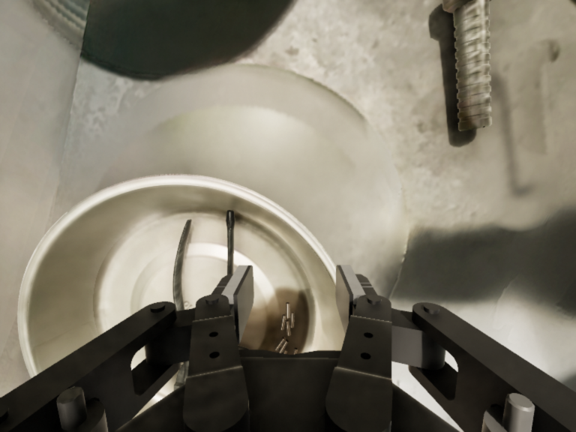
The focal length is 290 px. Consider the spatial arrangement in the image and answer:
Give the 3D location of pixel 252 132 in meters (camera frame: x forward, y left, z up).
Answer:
(0.222, 0.027, 0.064)

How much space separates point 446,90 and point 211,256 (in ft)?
0.712

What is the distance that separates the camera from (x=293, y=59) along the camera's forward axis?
0.698ft

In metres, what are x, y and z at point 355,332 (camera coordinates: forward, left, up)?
(0.081, -0.019, -0.032)

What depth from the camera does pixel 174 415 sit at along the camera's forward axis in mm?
63

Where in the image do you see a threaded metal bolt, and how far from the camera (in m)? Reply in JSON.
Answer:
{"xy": [472, 37], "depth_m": 0.186}

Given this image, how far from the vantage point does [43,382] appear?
2.79 inches

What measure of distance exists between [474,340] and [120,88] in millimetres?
261

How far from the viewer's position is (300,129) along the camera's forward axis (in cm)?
22.1

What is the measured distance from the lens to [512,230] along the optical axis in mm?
229

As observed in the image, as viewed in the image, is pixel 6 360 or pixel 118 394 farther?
pixel 6 360

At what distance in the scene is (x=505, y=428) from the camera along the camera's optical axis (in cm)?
6.5

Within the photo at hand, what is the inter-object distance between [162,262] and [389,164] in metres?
0.196

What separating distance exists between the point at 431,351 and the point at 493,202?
0.583ft

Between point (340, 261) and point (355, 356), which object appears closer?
point (355, 356)

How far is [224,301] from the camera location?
0.110m

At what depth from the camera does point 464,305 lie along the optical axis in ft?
0.791

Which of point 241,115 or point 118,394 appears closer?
point 118,394
